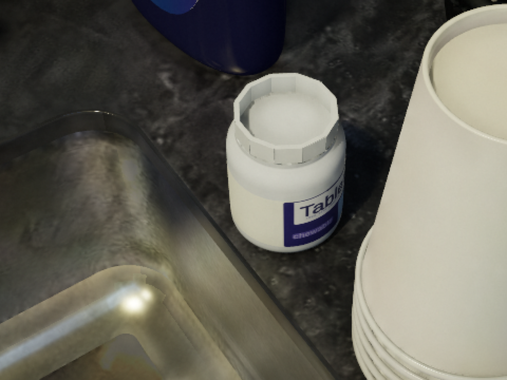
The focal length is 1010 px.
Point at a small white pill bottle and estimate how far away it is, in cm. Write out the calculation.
Position in the image: (295, 137)
Opposite edges: (286, 73), (286, 253)
Size in pixels = 253 - 73 = 180 px
Real size: about 7.5 cm
Depth = focal length * real size / size in pixels = 1010 * 7.5 / 180 = 42.1 cm
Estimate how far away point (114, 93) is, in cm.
48.1
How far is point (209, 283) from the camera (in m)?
0.51
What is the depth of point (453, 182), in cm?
28.9
